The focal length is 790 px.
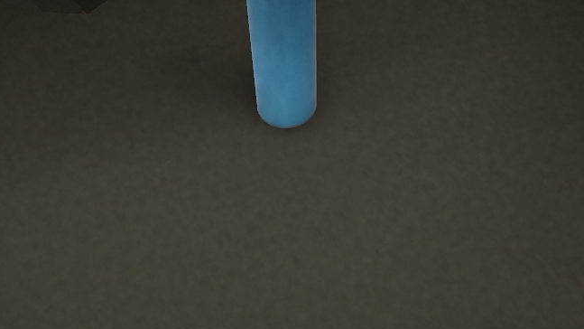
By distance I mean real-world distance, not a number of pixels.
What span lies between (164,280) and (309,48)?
2.56 inches

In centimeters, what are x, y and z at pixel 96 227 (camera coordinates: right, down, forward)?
(-4.8, 1.6, 19.6)

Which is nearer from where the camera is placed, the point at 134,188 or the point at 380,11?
the point at 134,188

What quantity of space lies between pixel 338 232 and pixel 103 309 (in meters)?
0.06

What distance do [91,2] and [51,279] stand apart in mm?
96

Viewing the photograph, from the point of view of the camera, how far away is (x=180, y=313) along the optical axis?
0.599 feet

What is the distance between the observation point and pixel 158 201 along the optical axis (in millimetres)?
199

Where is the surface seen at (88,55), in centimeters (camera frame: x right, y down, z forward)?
(-5.8, -3.1, 22.7)

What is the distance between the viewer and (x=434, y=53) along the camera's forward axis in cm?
22.4

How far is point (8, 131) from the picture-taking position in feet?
0.70

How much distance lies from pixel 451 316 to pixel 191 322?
0.06 meters

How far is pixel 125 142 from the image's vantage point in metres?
0.21

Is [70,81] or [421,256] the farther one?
[70,81]

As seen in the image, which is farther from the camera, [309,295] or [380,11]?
[380,11]

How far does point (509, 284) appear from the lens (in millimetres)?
184

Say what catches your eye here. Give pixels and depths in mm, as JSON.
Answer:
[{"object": "small blue cylinder", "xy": [278, 48], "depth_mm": 184}]

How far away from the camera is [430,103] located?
21.4 centimetres

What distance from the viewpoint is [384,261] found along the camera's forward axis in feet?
0.62
